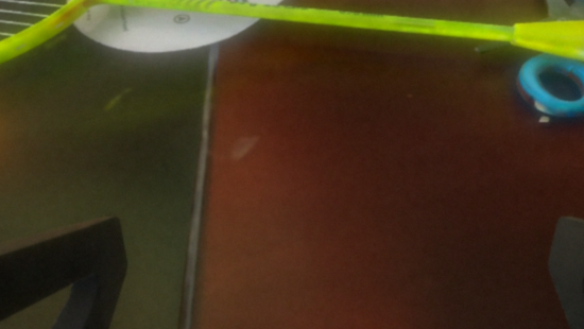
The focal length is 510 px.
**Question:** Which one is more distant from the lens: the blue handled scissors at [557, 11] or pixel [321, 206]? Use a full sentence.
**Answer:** For the blue handled scissors at [557, 11] versus pixel [321, 206], the deeper object is the blue handled scissors at [557, 11].

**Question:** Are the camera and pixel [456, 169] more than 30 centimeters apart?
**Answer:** no

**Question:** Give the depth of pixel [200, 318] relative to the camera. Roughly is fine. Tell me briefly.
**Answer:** Pixel [200, 318] has a depth from the camera of 16 centimeters.

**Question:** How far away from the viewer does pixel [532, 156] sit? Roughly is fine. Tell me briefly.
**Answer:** Looking through the camera, pixel [532, 156] is about 21 centimeters away.

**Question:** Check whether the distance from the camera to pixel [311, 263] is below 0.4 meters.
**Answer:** yes

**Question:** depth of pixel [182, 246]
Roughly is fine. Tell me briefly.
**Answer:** The distance between the lens and pixel [182, 246] is 18 centimeters.

